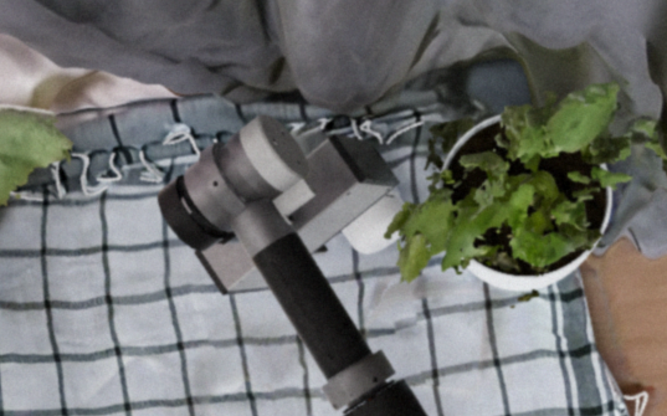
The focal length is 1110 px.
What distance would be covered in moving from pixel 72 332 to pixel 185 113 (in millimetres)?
244

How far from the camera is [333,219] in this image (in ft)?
2.925

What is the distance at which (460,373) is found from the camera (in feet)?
3.449

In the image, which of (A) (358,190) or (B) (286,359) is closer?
(A) (358,190)

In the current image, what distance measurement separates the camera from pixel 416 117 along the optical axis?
1.094m

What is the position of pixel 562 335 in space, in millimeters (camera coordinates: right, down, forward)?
(218, 122, 1044)

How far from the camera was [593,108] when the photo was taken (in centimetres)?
82.3

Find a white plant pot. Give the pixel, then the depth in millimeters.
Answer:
(487,195), 863 millimeters

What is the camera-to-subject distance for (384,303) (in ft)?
3.532

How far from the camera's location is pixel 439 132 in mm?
1026

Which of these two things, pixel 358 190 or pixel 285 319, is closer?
pixel 358 190

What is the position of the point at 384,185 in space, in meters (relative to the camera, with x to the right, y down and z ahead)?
(0.041, -0.018, 0.897)

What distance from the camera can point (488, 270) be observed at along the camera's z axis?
3.001 feet

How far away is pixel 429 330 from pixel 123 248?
1.043 feet

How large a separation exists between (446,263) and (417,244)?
0.109 metres

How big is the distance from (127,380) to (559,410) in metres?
0.420

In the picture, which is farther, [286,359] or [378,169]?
[286,359]

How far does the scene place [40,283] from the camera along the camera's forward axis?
3.692 ft
